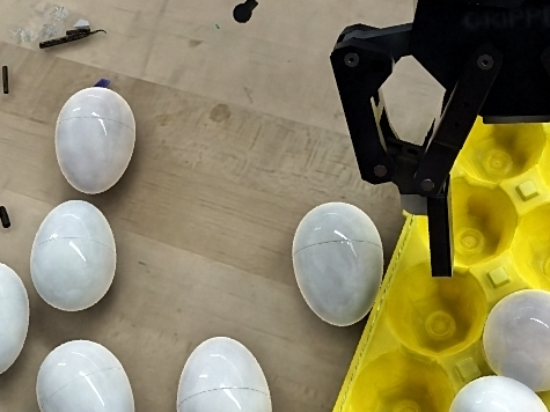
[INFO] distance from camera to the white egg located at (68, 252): 54.4 centimetres
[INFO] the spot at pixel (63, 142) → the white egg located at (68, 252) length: 7.0 centimetres
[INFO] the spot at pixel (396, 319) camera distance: 51.5 centimetres
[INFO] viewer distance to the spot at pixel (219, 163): 59.8 centimetres
